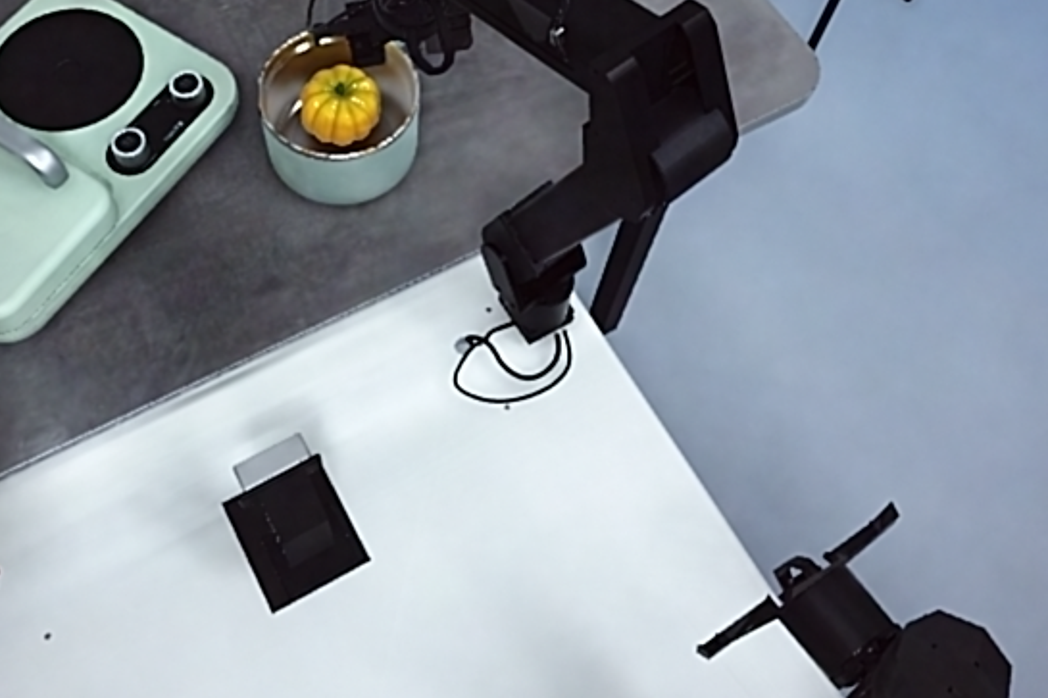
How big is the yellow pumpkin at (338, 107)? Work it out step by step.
Physical span ≈ 8.0 cm
Edges: (317, 136), (363, 74)
Span in the image = sqrt((363 - 317)^2 + (136 - 74)^2) = 77 px
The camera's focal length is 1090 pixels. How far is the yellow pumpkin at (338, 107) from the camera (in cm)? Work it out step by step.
Depth = focal length * physical span / span in the image = 1090 * 8.0 / 77 = 113.2 cm
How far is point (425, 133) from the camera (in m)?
1.150
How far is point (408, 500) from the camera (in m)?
0.958
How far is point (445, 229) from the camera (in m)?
1.095
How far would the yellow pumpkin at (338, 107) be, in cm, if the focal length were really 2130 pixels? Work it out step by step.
Depth = focal length * physical span / span in the image = 2130 * 8.0 / 77 = 221.3 cm
